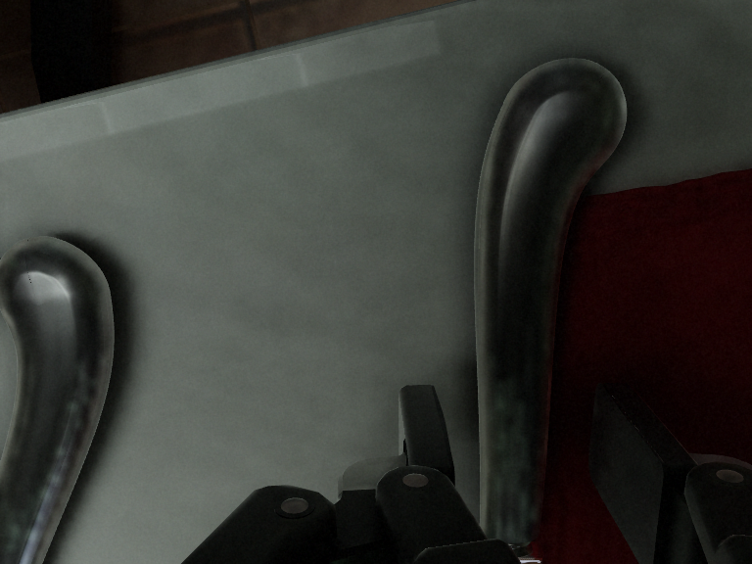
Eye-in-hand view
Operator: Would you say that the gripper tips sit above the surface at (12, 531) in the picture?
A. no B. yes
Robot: B
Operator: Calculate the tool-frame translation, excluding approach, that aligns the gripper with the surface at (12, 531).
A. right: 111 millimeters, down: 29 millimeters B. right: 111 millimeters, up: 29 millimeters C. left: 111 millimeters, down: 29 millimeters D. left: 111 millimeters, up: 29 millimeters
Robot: C
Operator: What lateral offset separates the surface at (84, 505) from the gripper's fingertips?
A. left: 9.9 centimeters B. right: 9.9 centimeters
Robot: A
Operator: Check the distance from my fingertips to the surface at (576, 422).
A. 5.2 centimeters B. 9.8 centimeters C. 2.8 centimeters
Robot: C
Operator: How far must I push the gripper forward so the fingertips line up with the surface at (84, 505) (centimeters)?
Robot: 2.2 centimeters
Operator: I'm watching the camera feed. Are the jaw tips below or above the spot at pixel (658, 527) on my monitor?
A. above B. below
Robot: A
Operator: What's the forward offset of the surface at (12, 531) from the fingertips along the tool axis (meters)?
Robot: 0.008 meters
